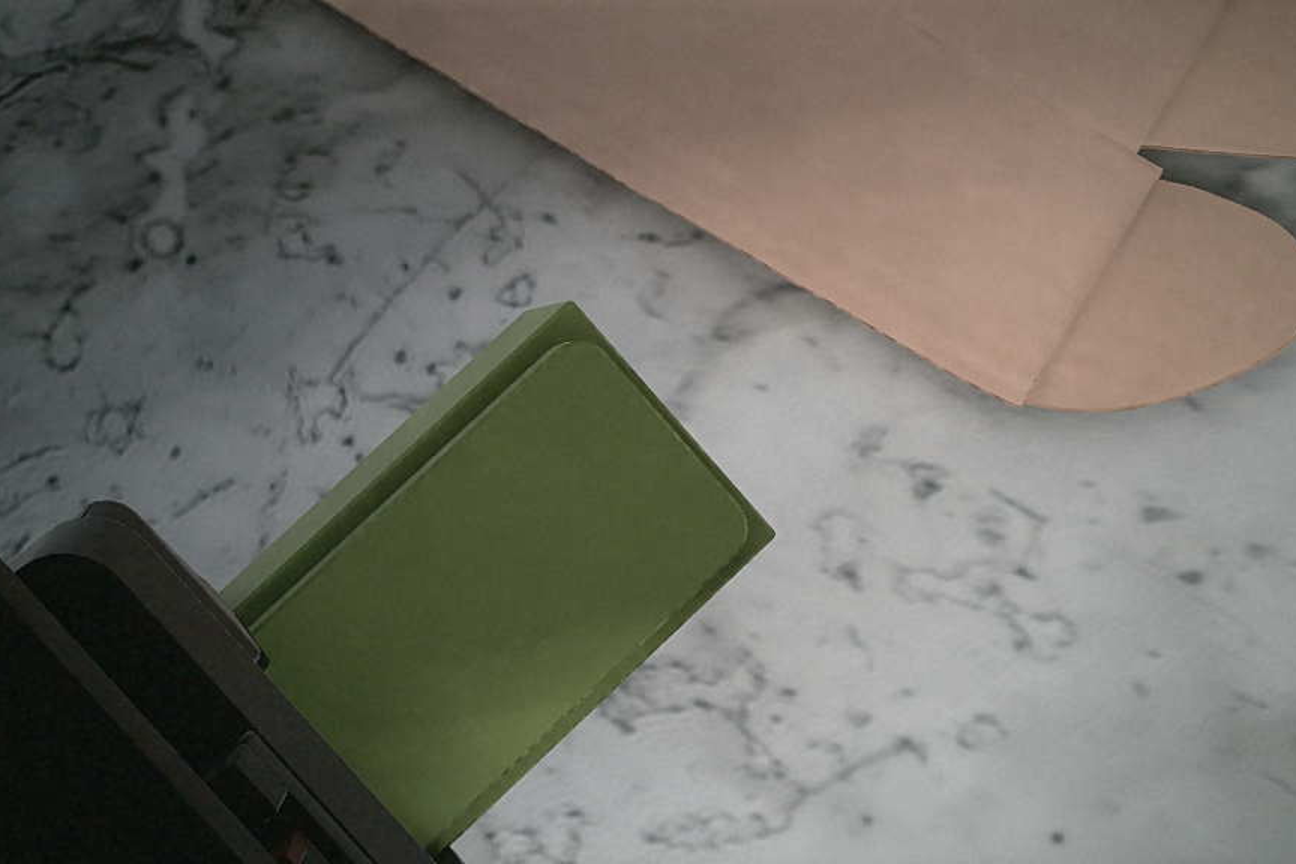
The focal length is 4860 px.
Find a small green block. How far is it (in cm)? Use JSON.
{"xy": [479, 653], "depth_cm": 47.5}
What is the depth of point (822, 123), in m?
0.658
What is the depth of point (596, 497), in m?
0.479
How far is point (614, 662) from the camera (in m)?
0.479
